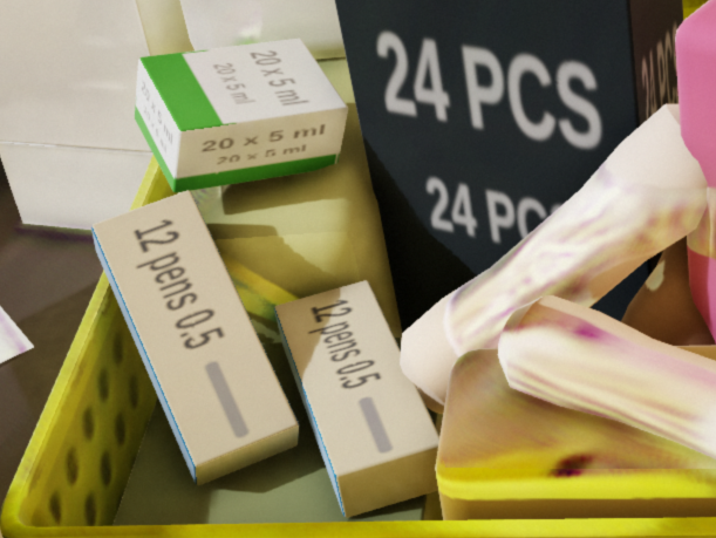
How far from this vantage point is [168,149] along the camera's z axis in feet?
1.376

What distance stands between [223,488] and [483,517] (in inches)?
3.06

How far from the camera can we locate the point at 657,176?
0.359 meters

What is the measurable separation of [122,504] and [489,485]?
0.342ft

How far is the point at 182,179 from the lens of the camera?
1.377 feet

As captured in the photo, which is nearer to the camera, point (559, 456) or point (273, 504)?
point (559, 456)

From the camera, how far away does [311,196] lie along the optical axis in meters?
0.428

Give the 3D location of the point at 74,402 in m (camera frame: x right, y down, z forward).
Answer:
(-0.071, 0.033, 0.385)

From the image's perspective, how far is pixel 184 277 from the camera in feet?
1.315

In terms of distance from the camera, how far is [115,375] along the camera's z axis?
41.3cm

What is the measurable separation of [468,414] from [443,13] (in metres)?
0.106

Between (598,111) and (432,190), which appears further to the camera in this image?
(432,190)

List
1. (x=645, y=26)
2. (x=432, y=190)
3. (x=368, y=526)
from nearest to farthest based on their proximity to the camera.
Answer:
(x=368, y=526)
(x=645, y=26)
(x=432, y=190)

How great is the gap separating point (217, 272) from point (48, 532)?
0.090 meters

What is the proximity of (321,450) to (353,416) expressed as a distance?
0.045 ft

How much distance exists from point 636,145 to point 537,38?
0.037 m

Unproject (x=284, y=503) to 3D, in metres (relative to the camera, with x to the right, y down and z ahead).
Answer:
(-0.018, 0.058, 0.381)

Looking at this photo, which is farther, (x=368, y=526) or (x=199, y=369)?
(x=199, y=369)

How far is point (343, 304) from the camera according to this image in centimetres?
41.7

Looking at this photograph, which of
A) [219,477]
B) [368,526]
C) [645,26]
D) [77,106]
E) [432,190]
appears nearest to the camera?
[368,526]

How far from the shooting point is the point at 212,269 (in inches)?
15.84

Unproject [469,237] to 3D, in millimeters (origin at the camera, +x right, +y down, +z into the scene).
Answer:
(31, -9, 430)

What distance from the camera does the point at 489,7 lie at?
380 millimetres
